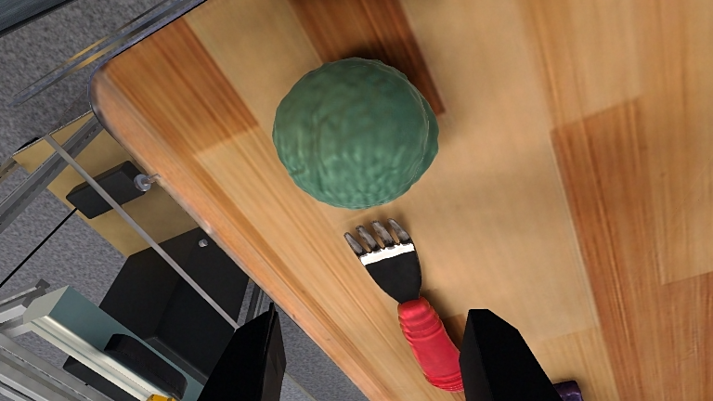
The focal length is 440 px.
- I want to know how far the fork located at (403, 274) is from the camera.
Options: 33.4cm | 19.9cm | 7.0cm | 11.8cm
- 19.9cm
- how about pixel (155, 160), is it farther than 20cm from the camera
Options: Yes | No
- No
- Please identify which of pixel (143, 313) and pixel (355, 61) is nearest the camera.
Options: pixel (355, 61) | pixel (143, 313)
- pixel (355, 61)
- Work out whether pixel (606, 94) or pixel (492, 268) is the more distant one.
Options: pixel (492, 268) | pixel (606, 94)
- pixel (492, 268)
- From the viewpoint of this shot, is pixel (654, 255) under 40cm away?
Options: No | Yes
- Yes
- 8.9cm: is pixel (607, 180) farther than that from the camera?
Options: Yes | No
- Yes
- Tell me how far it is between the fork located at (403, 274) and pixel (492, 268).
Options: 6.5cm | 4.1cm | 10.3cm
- 4.1cm
